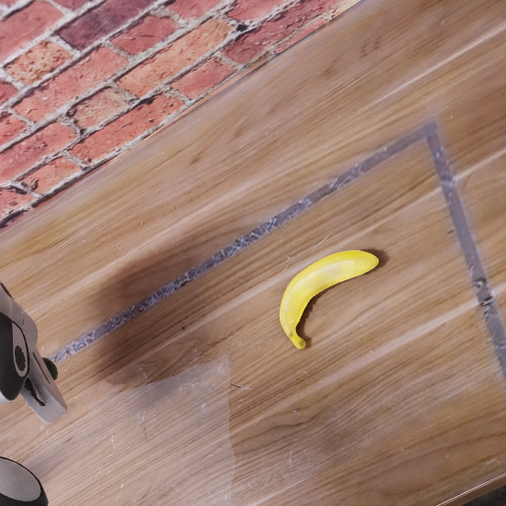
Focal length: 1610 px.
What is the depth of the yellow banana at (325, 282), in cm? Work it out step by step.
Actual size ~ 14.2 cm
Edge pixels: (284, 329), (354, 250)
Size in pixels = sqrt((354 - 284)**2 + (329 - 250)**2) = 106 px
Distance from the camera = focal length * actual size / size in pixels = 1610 * 14.2 / 106 = 215.7 cm
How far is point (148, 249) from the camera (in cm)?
234.8
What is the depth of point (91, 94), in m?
2.337
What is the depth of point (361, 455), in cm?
198.9
